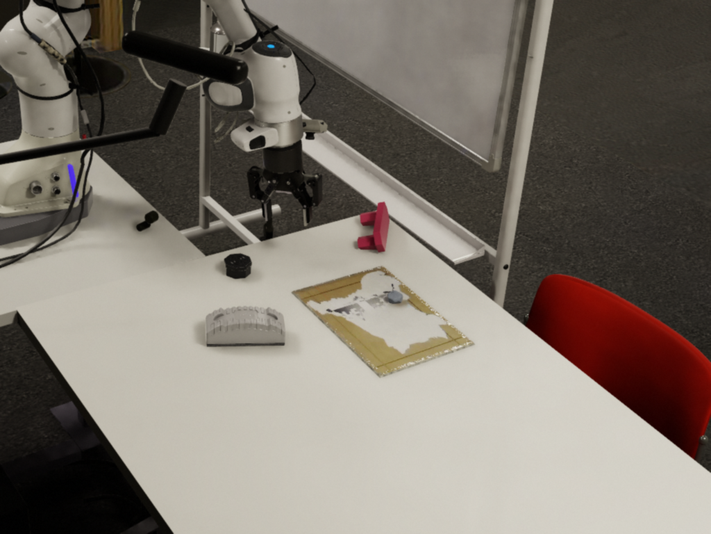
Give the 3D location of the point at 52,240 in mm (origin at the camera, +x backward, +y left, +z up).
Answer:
(-2334, 598, 51)

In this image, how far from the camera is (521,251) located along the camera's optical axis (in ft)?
12.784

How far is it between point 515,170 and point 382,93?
0.441 m

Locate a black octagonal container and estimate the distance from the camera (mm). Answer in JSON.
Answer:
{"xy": [241, 263], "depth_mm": 2261}

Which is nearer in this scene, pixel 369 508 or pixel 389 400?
pixel 369 508

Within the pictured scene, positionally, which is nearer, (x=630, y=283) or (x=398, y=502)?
(x=398, y=502)

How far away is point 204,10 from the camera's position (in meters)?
3.269

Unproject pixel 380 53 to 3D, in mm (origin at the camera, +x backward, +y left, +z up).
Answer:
(-2627, -56, 474)

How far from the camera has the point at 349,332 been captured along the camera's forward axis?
7.016 ft

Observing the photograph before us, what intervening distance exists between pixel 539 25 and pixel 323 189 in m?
2.022

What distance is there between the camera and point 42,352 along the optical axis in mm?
2048

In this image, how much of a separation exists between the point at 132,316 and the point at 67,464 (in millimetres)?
845

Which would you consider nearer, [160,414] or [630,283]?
[160,414]

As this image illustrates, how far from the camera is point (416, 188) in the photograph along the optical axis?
4.217 meters

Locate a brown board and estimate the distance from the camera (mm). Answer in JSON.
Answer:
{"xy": [398, 338], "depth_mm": 2133}

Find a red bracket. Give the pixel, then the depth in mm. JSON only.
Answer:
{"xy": [364, 243], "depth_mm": 2382}

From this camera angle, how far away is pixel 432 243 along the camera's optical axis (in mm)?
2542

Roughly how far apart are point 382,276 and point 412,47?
539 mm

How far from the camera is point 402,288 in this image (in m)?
2.273

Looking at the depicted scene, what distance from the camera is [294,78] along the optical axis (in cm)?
212.0

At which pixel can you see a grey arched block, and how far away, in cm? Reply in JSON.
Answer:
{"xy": [242, 320], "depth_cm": 206.2}
